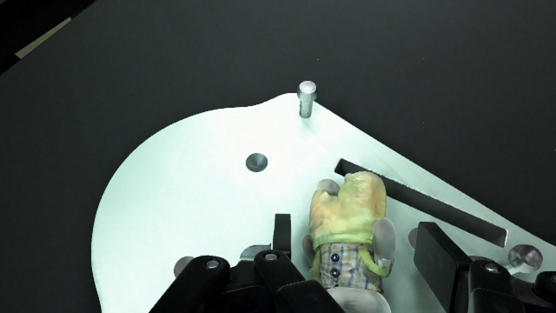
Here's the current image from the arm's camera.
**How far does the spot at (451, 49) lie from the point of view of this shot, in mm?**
Depth: 288 millimeters.

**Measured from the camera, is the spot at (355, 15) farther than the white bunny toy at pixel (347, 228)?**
yes

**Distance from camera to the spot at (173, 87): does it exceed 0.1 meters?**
yes

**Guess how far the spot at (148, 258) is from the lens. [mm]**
Maybe 180 millimeters.

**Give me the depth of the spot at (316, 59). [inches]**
Its depth is about 11.1 inches.

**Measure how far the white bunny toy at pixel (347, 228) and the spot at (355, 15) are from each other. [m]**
Close to 0.224 meters.

